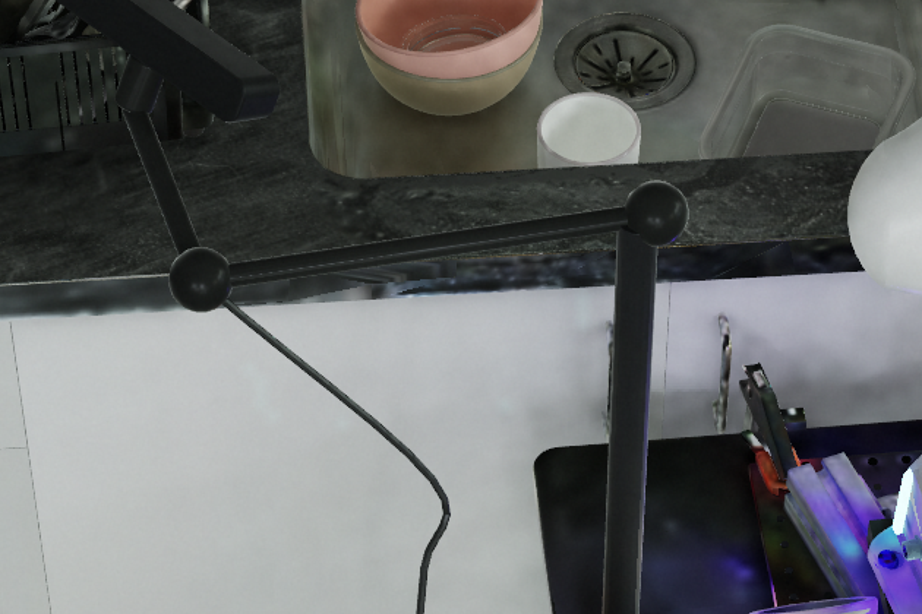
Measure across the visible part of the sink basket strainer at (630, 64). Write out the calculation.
Real size ≈ 8.0 cm
Opposite edges: (575, 64), (672, 64)
Size in pixels = 672 - 575 = 97 px
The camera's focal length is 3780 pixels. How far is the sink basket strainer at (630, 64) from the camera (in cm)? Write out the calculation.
Distance = focal length × real size / size in pixels = 3780 × 8.0 / 97 = 311.8 cm
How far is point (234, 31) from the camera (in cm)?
292.0
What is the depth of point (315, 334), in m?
2.83
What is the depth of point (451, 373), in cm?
286.9
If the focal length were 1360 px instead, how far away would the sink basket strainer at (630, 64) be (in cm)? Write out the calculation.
Distance = focal length × real size / size in pixels = 1360 × 8.0 / 97 = 112.2 cm
